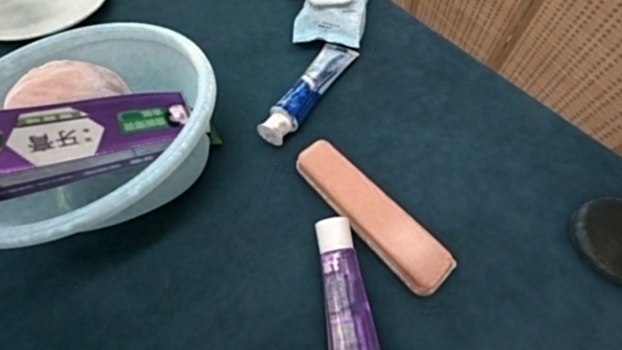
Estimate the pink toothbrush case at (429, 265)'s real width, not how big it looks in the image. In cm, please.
4.5 cm.

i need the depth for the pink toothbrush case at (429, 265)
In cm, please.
23.1 cm.

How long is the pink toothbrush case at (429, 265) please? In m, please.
0.188 m.

